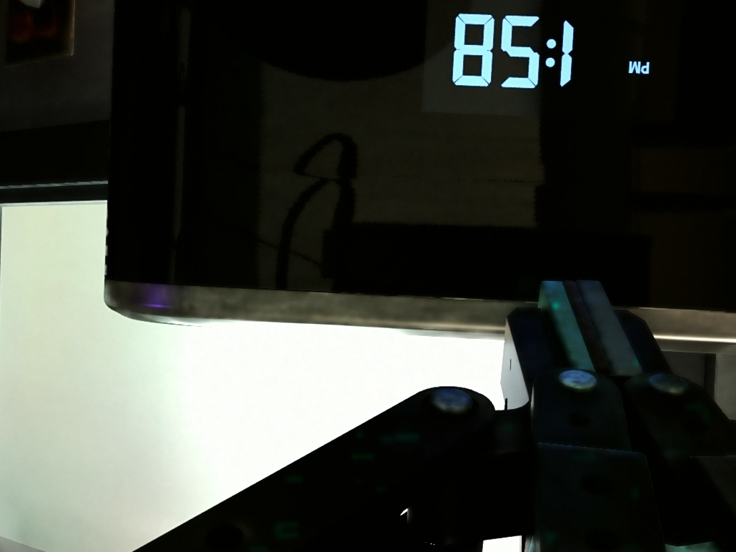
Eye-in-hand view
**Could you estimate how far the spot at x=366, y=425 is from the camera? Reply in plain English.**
From the lens, the spot at x=366, y=425 is about 114 millimeters away.

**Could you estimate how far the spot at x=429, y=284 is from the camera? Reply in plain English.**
From the lens, the spot at x=429, y=284 is about 187 millimeters away.

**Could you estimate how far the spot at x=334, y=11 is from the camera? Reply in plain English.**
From the lens, the spot at x=334, y=11 is about 187 millimeters away.

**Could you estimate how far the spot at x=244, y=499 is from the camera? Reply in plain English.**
From the lens, the spot at x=244, y=499 is about 99 millimeters away.

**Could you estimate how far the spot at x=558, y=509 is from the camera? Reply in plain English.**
From the lens, the spot at x=558, y=509 is about 89 millimeters away.

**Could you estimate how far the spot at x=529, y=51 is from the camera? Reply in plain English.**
From the lens, the spot at x=529, y=51 is about 184 millimeters away.

